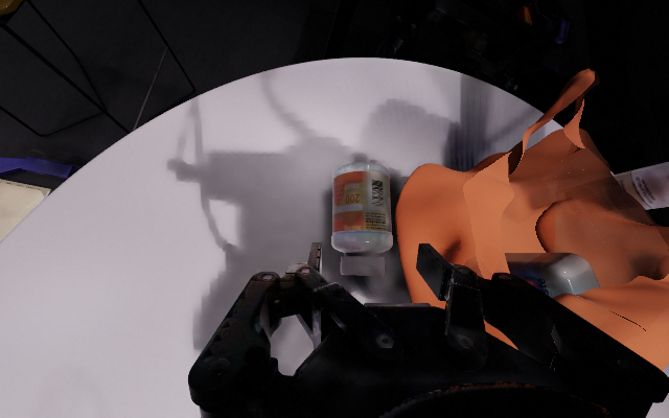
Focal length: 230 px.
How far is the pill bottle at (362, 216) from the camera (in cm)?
19.8
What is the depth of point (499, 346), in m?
0.077
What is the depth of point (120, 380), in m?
0.170
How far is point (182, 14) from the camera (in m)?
1.347
